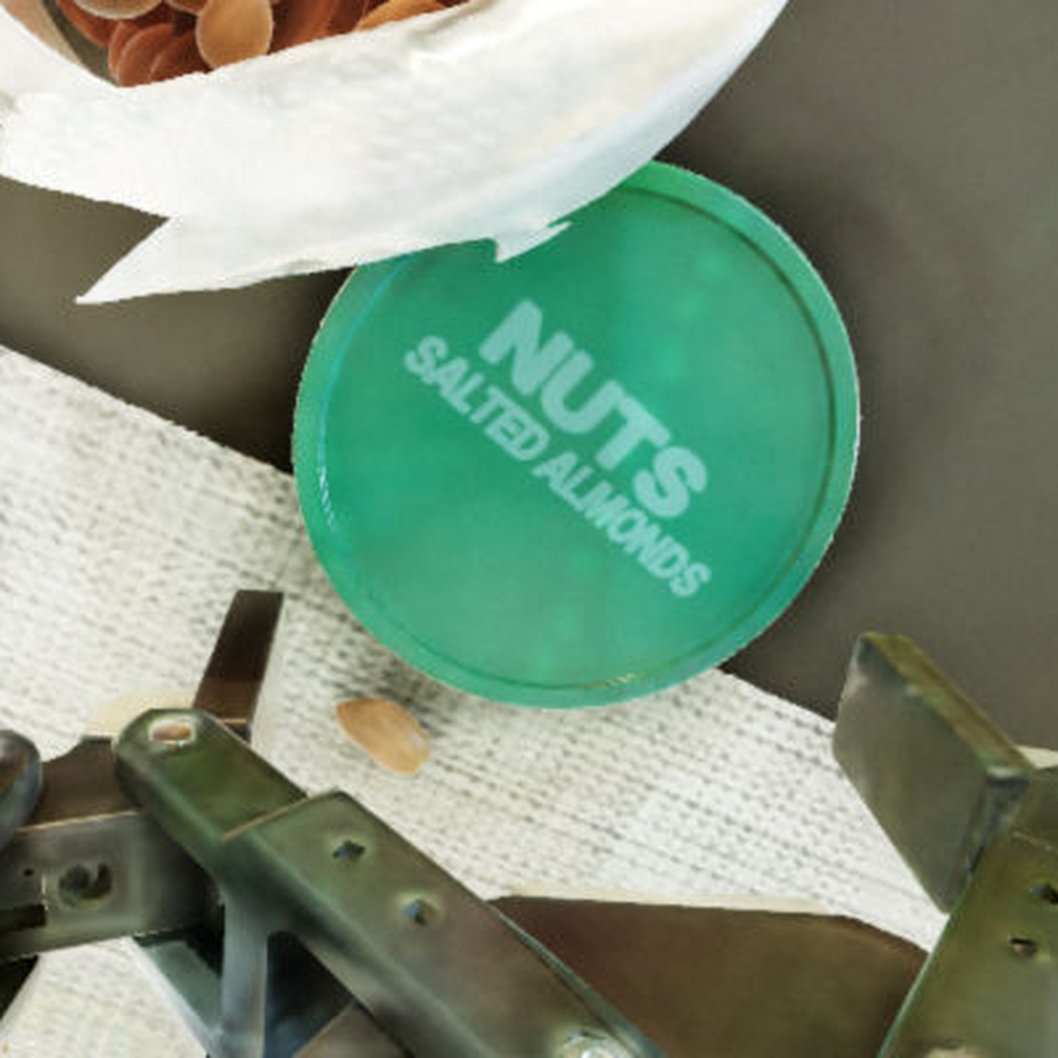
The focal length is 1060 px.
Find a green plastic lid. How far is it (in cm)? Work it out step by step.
Location: (694, 406)
Opposite edges: (312, 549), (851, 356)
Size in pixels = √((851 − 312)² + (549 − 356)²) = 573 px
Actual size ≈ 8.7 cm
Distance from the camera = focal length × actual size ÷ size in pixels = 1060 × 8.7 ÷ 573 = 16.1 cm
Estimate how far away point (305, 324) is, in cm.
16.3
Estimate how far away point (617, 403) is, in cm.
16.0
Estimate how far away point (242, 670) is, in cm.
13.0
